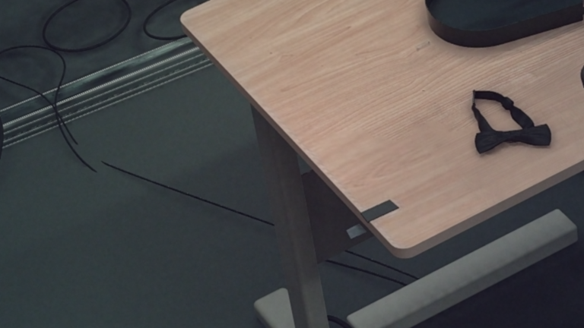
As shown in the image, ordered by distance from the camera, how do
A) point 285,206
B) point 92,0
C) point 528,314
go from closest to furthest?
point 285,206
point 528,314
point 92,0

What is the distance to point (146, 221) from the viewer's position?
373.3 cm

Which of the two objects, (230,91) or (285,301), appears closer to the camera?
(285,301)

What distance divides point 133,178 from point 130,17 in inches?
17.41

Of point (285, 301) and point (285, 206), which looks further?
point (285, 301)

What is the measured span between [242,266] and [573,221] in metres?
0.541

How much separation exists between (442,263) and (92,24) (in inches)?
37.55

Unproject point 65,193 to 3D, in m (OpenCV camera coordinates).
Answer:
(-0.387, 0.050, 3.814)

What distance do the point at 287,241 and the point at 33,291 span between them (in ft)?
1.951

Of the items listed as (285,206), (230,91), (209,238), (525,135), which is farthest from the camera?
(230,91)

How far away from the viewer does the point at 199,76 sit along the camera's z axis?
4001 mm

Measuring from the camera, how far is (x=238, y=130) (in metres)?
3.875

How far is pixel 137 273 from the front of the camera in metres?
3.641

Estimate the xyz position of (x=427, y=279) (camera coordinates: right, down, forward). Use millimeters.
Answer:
(213, 182, 3488)

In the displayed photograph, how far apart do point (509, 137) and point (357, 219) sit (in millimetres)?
559

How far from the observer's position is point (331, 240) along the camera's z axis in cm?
331.1

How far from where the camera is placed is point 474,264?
11.481 feet

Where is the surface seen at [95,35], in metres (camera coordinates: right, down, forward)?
(-0.365, -0.239, 4.133)

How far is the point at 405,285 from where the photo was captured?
350.8 centimetres

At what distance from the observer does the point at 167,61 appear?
156.17 inches

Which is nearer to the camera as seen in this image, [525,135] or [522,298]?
[525,135]

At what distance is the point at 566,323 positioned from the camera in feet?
11.245

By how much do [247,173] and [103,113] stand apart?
328 millimetres
